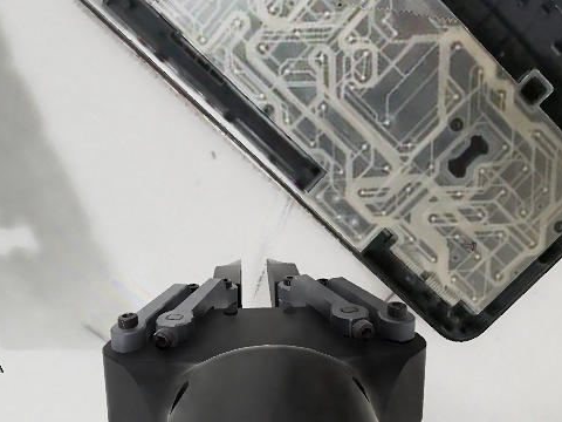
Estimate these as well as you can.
[request] If I drew a straight line from the spot at column 506, row 222 to the keyboard circuit membrane at column 369, row 86, how long would it be (millimetres)? Return JSON.
[reply] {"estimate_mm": 121}
[request] If I drew a straight line from the spot at column 281, row 73 to the spot at column 360, row 355, how long would it be (millimetres)? Return JSON.
[reply] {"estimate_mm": 172}
[request] If I drew a straight line from the spot at column 245, row 92 to the spot at column 374, row 211, how long would it be (millimetres)? Return JSON.
[reply] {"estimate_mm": 106}
[request] If I drew a straight line from the spot at column 193, row 360 to the spot at column 307, row 204, how long would it be (millimetres)? Return JSON.
[reply] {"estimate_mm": 158}
[request] Is the spot at column 193, row 360 set back farther from the camera than the keyboard circuit membrane at column 369, row 86? Return JSON.
[reply] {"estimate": false}
[request] Guess how far the spot at column 374, row 211 is from the lens. Report lengths in millimetres. Return JSON.
[reply] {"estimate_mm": 255}
[request] In this picture, how far from the camera is the spot at column 506, row 222 (millimetres)? Return JSON.
[reply] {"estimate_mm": 265}
